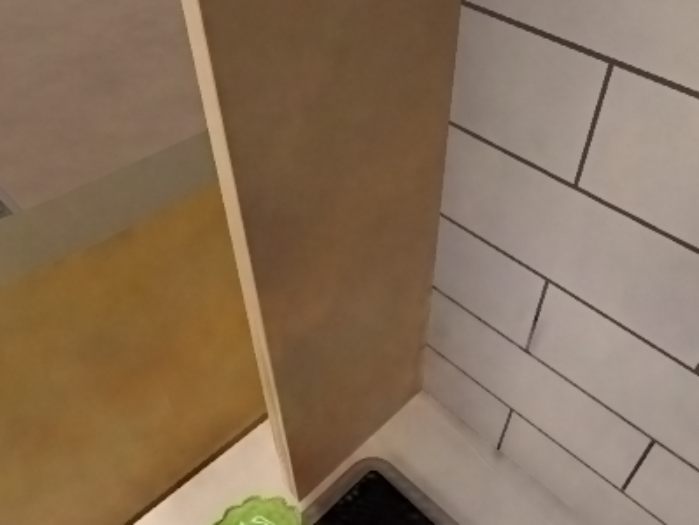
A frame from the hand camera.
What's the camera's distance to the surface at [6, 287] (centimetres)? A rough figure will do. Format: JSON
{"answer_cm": 16}
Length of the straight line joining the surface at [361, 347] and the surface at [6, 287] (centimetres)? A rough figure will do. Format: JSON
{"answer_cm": 11}
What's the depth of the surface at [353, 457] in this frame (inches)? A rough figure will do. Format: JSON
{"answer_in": 10}
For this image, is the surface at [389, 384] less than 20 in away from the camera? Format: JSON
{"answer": true}
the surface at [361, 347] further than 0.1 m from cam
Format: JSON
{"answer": true}
